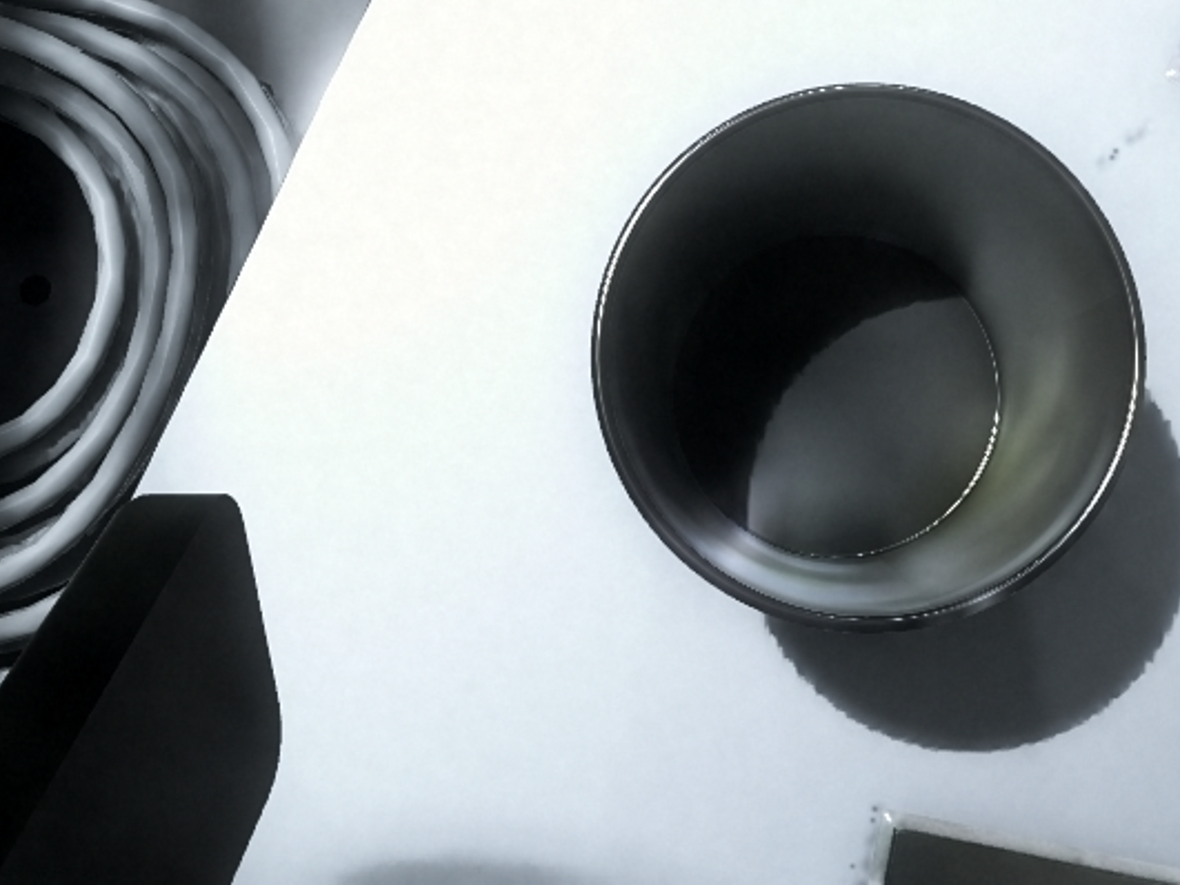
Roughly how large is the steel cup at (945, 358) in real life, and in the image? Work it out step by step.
True size ≈ 7.2 cm
Endpoints: (591, 358), (1146, 358)
Apparent size = 1146 - 591 = 555 px
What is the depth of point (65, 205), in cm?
32.9
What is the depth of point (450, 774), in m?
0.265
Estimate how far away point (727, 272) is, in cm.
27.6
